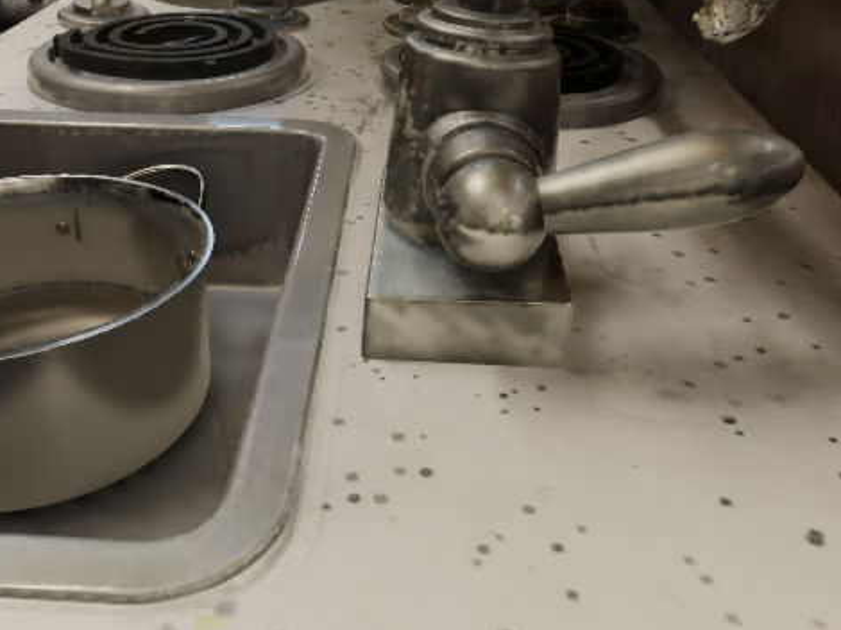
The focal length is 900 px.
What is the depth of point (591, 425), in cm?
20.3
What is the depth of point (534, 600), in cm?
15.9
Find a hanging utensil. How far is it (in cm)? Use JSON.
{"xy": [738, 6], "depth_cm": 27.0}
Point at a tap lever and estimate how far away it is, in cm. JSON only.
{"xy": [469, 190], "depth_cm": 19.3}
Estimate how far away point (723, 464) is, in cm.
19.2
